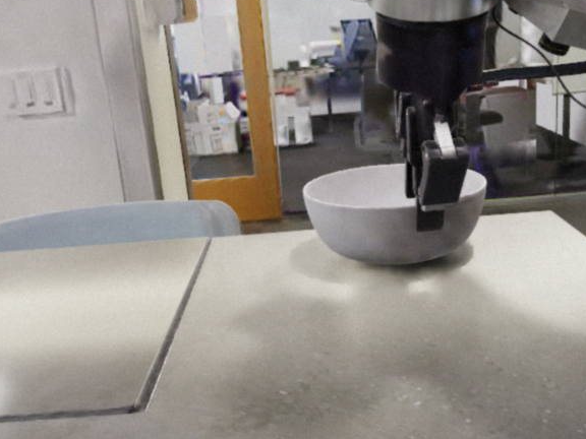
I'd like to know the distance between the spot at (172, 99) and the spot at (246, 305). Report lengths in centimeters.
170.3 cm
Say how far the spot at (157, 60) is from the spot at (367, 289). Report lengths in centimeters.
158.7 cm
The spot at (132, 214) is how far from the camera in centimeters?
120.9 cm
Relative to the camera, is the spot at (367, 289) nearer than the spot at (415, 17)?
No
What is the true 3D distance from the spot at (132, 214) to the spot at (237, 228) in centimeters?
19.0 cm
